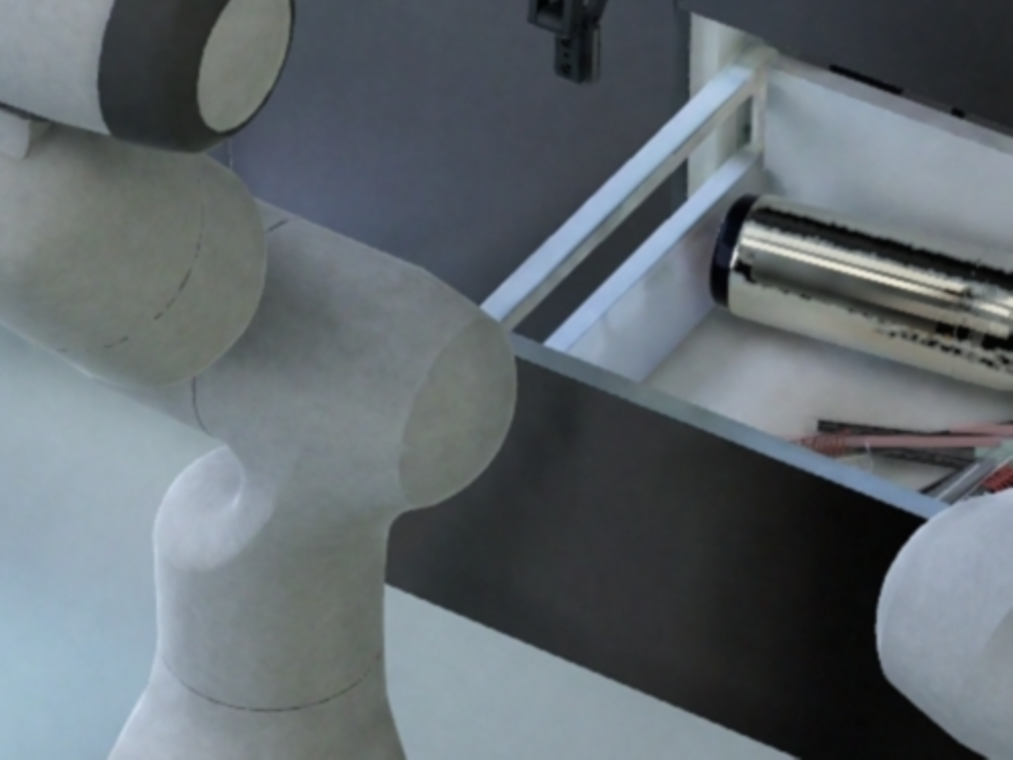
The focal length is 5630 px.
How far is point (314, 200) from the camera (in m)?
3.398
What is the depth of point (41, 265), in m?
2.352
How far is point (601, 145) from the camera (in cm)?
322.7
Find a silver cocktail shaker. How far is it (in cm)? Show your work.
Pixel: (950, 281)
Opposite edges: (855, 349), (886, 224)
Size in the image = √((886 − 855)² + (349 − 224)²) = 129 px
Actual size ≈ 7.1 cm
Distance from the camera = focal length × actual size ÷ size in the image = 5630 × 7.1 ÷ 129 = 309.9 cm
